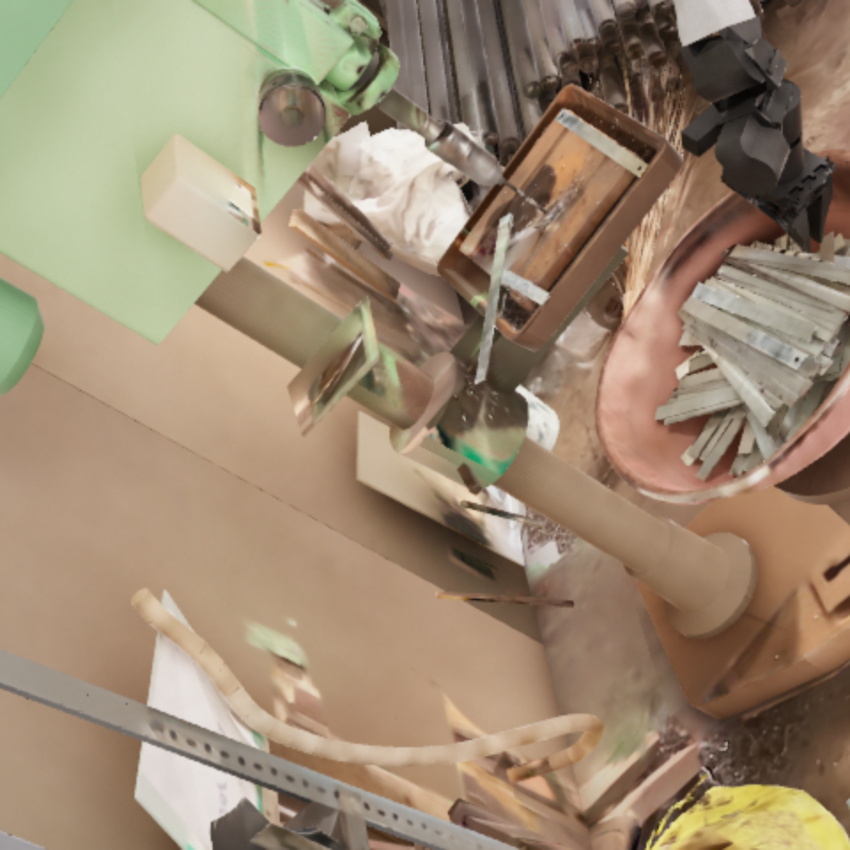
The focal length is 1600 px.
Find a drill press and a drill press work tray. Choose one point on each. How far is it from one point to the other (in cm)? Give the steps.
Drill press: pixel (378, 80), depth ≈ 198.7 cm
Drill press work tray: pixel (567, 238), depth ≈ 216.0 cm
Gap across the image ≈ 30.8 cm
Depth gap = 216.0 - 198.7 = 17.3 cm
Distance = √(gap across the image² + depth gap²) = √(30.8² + 17.3²) = 35.3 cm
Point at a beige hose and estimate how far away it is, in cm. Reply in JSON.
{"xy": [177, 633], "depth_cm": 206.2}
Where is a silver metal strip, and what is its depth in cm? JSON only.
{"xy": [751, 337], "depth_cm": 183.9}
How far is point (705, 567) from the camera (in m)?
2.62
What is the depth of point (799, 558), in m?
2.59
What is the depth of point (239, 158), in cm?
201.3
